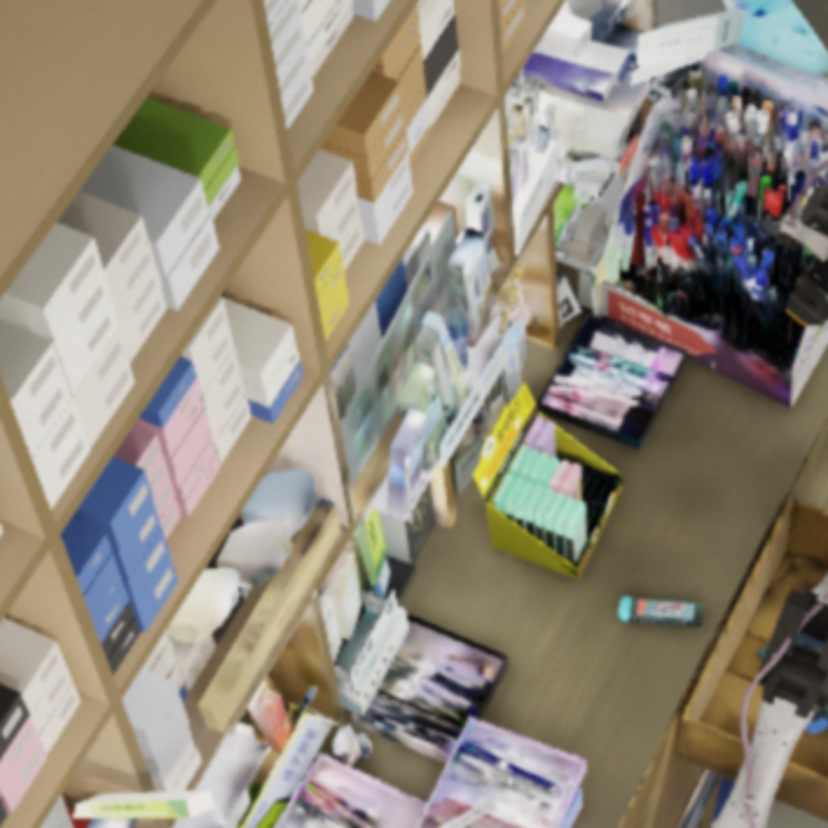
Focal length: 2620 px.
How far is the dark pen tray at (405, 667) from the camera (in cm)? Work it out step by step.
Real span ≈ 14.5 cm
Edges: (397, 654), (493, 695)
Span in pixels = sqrt((493 - 397)^2 + (695 - 654)^2) = 104 px
Depth = focal length * real span / span in pixels = 2620 * 14.5 / 104 = 365.3 cm
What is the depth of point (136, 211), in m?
2.520
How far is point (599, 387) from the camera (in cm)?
376.5
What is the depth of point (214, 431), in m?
2.861
